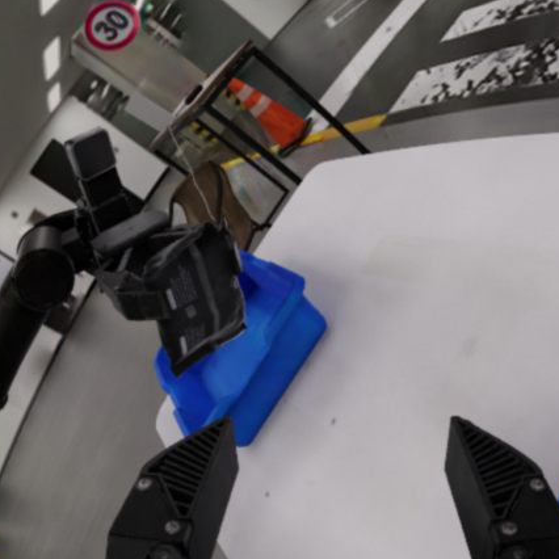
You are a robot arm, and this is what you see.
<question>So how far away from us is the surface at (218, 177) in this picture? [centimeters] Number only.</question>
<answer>201.4</answer>
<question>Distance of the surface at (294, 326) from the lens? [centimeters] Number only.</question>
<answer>55.3</answer>
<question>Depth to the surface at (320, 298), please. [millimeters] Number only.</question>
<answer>639</answer>
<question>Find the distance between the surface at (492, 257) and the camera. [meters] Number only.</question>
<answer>0.433</answer>
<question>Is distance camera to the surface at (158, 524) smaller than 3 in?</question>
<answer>No.</answer>
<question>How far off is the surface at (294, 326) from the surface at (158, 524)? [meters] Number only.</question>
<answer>0.433</answer>
